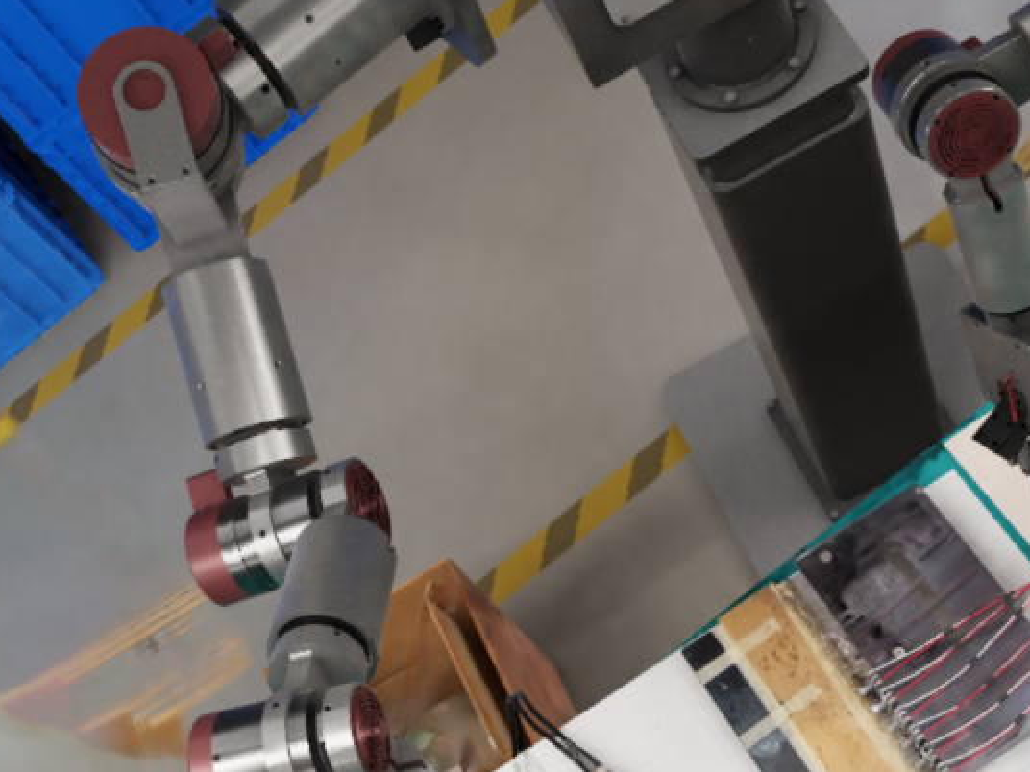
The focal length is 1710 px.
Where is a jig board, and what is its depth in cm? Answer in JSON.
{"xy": [804, 642], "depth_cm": 134.5}
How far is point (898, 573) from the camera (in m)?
1.325
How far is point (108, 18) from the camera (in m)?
2.441
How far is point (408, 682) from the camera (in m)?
2.118
